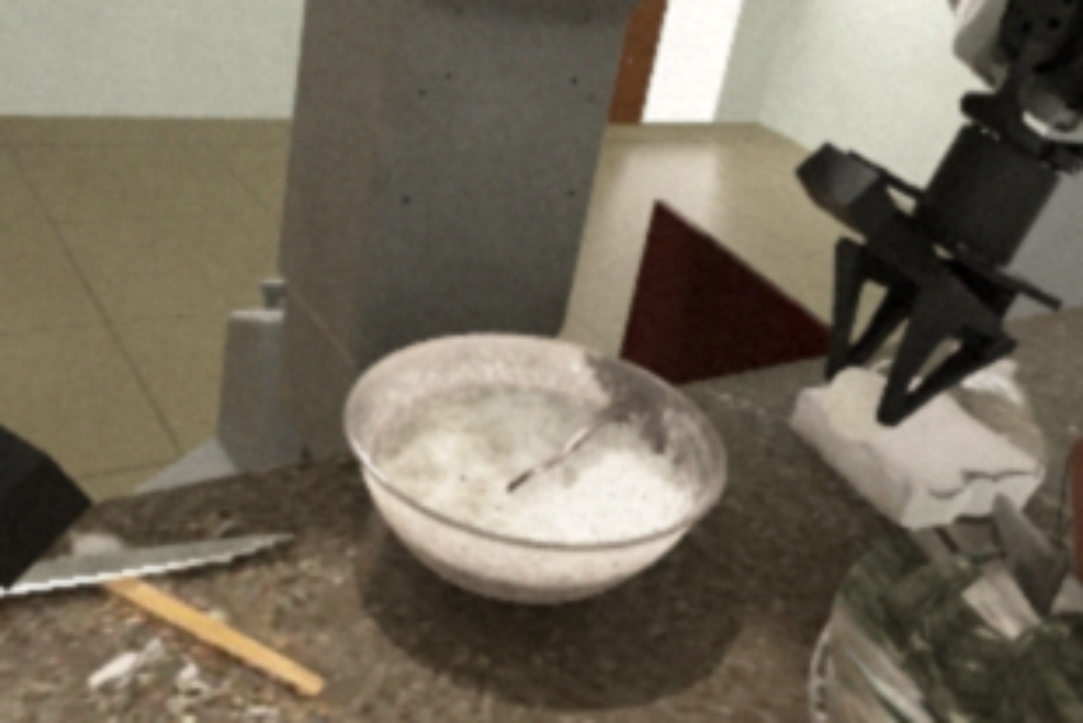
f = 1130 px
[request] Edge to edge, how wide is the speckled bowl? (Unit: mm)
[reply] That'd be about 172 mm.
